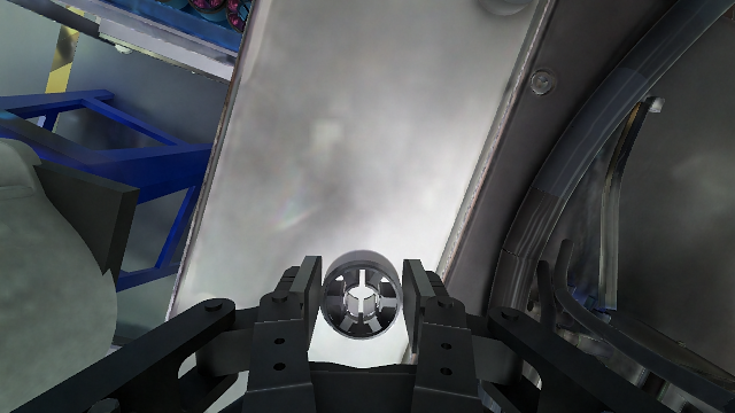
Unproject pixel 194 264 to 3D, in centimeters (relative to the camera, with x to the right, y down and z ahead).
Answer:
(-10.5, 3.5, 22.1)

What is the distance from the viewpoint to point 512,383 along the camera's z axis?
0.11 metres

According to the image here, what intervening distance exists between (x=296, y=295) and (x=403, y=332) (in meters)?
0.14

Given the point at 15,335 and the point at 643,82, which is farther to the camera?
the point at 643,82

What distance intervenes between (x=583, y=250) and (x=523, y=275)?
0.05 meters

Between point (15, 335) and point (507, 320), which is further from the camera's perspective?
point (15, 335)

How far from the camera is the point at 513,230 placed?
199mm

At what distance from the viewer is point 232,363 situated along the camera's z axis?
4.16 inches

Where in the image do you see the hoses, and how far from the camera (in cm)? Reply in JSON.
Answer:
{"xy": [643, 357], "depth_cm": 11.4}

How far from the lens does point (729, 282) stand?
0.23 m

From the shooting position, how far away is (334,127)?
212 millimetres

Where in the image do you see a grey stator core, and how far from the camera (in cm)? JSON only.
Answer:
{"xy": [388, 294], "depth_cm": 15.6}

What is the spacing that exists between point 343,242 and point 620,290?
174mm

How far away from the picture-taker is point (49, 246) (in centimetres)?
18.3

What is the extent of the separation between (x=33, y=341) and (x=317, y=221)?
0.474 ft

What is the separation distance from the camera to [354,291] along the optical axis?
230 mm

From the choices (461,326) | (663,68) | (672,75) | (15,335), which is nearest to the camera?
(461,326)

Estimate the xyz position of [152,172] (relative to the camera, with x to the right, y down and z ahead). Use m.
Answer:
(-0.423, -0.067, 0.710)

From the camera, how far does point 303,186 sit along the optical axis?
0.22 metres
